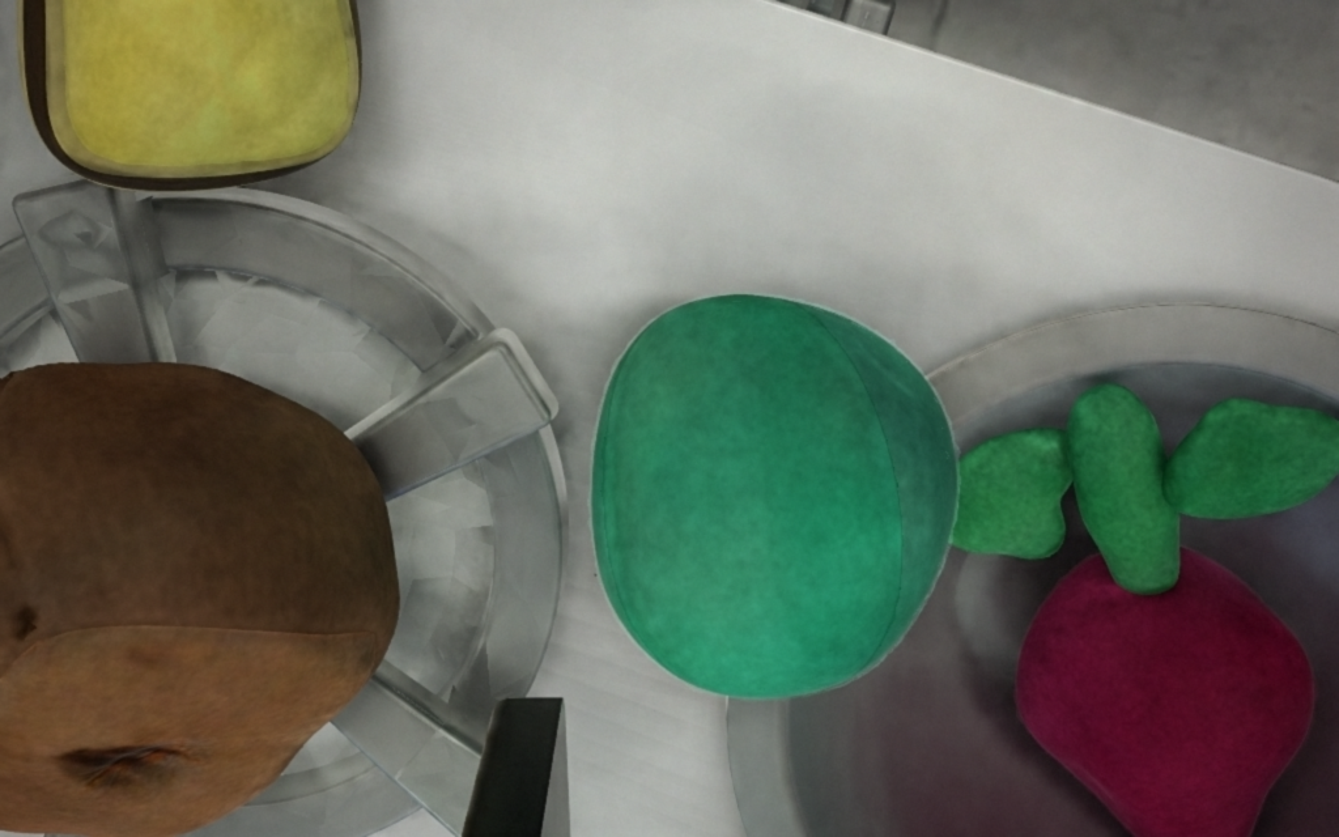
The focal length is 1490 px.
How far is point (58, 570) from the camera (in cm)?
20.3
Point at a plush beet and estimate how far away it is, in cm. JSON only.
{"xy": [1201, 753], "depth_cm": 30.7}
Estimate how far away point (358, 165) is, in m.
0.271
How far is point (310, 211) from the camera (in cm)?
26.6
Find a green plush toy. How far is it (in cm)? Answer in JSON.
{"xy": [714, 546], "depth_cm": 23.2}
